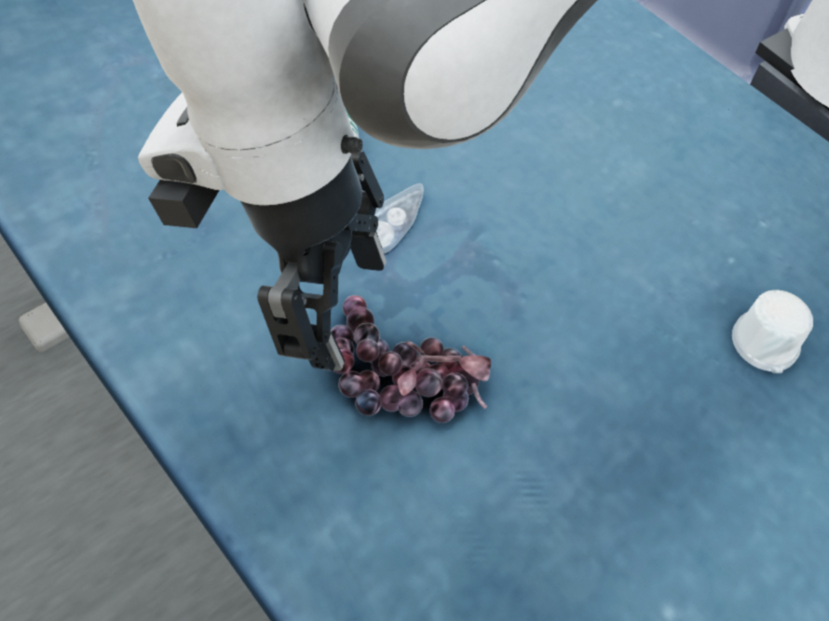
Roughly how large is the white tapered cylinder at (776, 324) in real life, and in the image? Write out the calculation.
Physical size ≈ 6.2 cm
Edge pixels: (754, 358), (796, 296)
Size in the image = √((796 − 754)² + (358 − 296)²) = 75 px
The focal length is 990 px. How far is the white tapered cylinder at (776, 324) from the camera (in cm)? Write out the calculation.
Distance = focal length × physical size ÷ size in the image = 990 × 6.2 ÷ 75 = 81.8 cm
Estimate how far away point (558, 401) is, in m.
0.79
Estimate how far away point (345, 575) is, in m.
0.69
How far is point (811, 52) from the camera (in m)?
1.03
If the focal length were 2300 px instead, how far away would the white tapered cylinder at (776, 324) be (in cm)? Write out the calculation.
Distance = focal length × physical size ÷ size in the image = 2300 × 6.2 ÷ 75 = 190.1 cm
